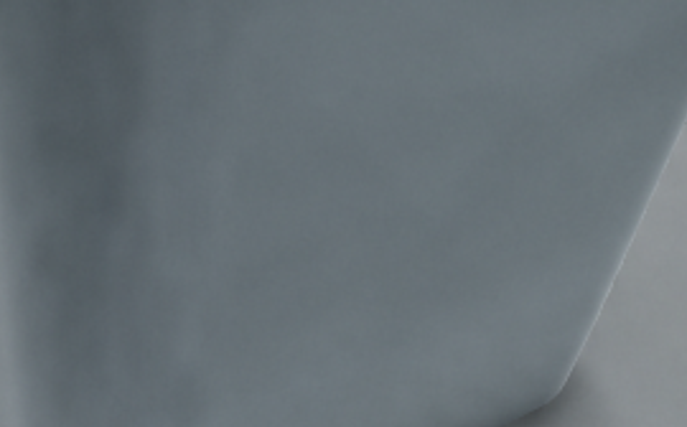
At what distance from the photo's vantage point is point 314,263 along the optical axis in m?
0.266

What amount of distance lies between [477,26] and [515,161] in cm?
5.2

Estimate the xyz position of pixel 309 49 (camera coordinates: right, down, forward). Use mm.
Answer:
(-7, -31, 220)

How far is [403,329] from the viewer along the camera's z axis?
0.308m

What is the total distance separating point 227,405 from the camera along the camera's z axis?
0.926ft

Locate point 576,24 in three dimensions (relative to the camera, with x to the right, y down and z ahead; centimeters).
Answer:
(5.4, -4.4, 26.5)

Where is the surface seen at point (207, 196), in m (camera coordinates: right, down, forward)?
(-0.027, -0.003, 0.231)

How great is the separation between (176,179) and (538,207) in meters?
0.119

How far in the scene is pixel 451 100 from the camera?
256mm

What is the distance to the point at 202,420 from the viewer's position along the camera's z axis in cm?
28.0

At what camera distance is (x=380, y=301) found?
0.292 metres

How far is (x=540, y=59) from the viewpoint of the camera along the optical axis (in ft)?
0.872

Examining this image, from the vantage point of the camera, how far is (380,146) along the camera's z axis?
0.252m

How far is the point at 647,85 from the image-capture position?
0.987 ft
